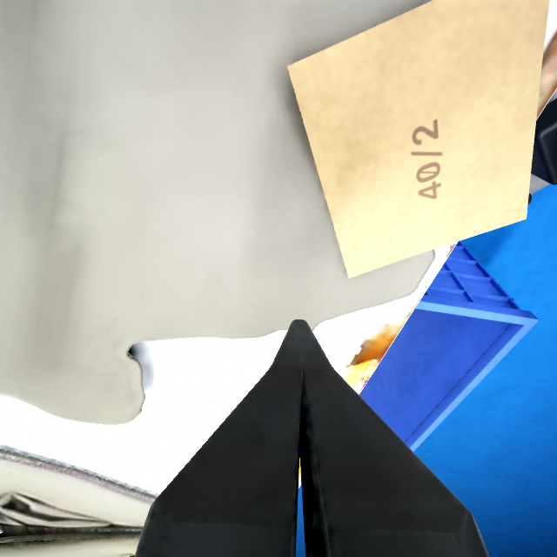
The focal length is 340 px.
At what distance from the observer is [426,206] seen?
164 mm

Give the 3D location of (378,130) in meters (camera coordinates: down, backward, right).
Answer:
(-0.061, -0.140, 0.041)

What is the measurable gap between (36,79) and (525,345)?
64.41 inches

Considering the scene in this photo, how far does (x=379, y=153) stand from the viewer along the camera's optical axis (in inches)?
5.73

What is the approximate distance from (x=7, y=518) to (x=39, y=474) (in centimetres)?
9.0

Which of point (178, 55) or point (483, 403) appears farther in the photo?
point (483, 403)

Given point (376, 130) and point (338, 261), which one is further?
point (338, 261)

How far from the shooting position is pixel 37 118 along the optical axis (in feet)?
0.38

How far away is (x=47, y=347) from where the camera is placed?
178mm

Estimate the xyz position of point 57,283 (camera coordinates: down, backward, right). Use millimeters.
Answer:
(2, -155, -102)

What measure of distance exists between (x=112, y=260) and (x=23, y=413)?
0.707 feet

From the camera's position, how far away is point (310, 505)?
0.286 feet

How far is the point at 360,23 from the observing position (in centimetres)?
11.9

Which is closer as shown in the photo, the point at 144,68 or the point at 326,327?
the point at 144,68

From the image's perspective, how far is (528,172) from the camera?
0.517 feet

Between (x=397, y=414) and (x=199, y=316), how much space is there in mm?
1116

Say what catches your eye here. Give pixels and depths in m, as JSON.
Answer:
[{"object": "brown paper slip", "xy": [439, 88], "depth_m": 0.133}]

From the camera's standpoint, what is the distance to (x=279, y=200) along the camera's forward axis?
15.8 centimetres
